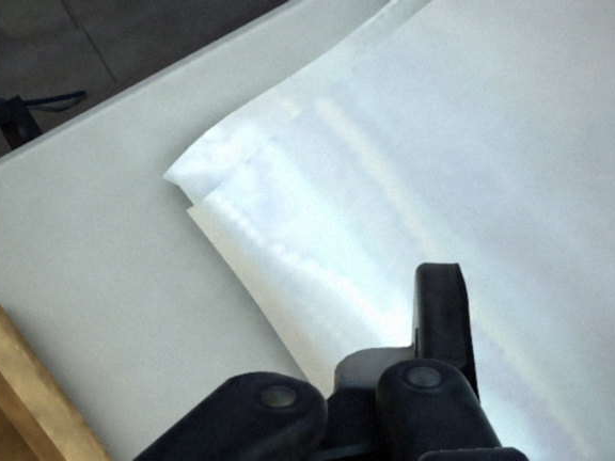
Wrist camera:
Is the wooden tray wall at pixel x=13, y=378 located more distant from the camera compared to the spot at x=73, y=74? (yes/no)
No
Is the spot at x=240, y=436 located more distant from the camera compared to the spot at x=198, y=186? (yes/no)
No
Find the depth of the spot at x=310, y=130. Roughly is fine.
The camera is 32cm from the spot at x=310, y=130.
the spot at x=183, y=159 further than 20cm from cam
(yes/no)
Yes
Quick sanity check: the spot at x=420, y=162 more than 70cm out from the camera? (yes/no)
No
Would the spot at x=570, y=439 be more than 45cm from the camera in this shot? (yes/no)
No
need distance the wooden tray wall at pixel x=13, y=378 to the spot at x=570, y=439
Roughly is fine.
About 19cm.
